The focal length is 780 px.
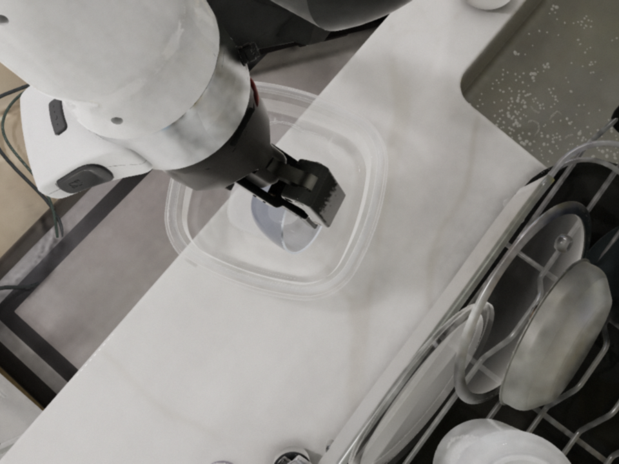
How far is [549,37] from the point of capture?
937 mm

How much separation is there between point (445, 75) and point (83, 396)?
1.358 feet

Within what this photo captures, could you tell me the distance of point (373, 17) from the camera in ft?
1.05

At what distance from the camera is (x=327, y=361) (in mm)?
652

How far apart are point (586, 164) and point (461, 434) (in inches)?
10.32

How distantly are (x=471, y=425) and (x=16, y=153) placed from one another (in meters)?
1.25

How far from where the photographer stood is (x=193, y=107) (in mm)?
371

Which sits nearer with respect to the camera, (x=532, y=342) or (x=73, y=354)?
(x=532, y=342)

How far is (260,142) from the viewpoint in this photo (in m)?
0.46

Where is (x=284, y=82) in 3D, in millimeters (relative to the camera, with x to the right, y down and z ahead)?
(-52, -312, 1614)

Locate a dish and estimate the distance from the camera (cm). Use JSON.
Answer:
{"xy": [543, 337], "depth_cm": 51.2}

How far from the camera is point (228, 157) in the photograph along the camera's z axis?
43.7 cm

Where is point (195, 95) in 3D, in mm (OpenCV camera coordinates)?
(-54, -65, 367)

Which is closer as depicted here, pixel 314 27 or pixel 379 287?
pixel 314 27

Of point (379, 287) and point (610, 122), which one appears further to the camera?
point (379, 287)

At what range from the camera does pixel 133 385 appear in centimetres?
64.3

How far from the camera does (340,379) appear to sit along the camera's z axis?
65.1 cm

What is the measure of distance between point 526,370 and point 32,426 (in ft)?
1.30
